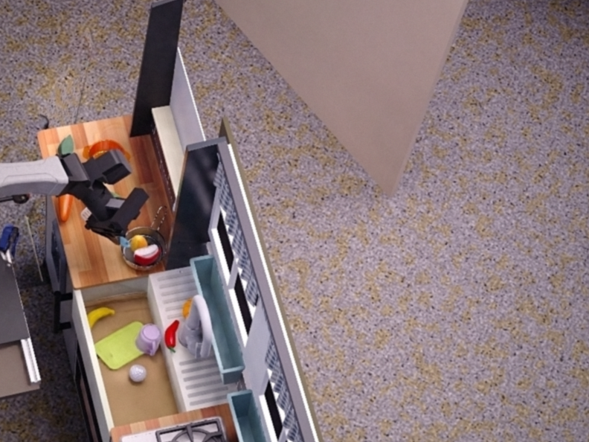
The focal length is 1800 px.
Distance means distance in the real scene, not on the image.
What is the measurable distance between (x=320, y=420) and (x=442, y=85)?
102.0cm

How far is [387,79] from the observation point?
167.77 inches

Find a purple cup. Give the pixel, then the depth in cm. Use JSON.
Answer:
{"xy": [147, 334], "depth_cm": 378.6}

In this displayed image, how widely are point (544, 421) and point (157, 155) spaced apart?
3.880 feet

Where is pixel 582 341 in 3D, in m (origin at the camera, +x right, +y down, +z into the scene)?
(0.716, 0.300, 4.467)

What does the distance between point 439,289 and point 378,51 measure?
646 mm

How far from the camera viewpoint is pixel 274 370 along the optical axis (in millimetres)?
3262

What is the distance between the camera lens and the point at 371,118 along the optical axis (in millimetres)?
4431

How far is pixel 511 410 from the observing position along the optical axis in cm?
435.6

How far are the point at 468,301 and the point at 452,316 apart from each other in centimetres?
6.1

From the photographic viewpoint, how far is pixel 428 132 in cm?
469.2

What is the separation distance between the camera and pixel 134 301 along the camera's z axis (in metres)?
3.883

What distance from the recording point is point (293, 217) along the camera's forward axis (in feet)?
14.836

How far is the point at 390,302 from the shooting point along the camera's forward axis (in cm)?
444.8

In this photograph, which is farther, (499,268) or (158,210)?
(499,268)

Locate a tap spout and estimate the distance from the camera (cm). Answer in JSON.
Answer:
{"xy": [195, 311], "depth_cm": 361.3}

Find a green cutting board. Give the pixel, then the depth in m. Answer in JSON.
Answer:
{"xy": [123, 353], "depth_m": 3.803}

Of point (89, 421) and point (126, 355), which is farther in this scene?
point (89, 421)

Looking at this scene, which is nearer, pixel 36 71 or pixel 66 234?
pixel 66 234

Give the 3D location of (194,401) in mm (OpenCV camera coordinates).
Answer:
(-206, 371, 3689)
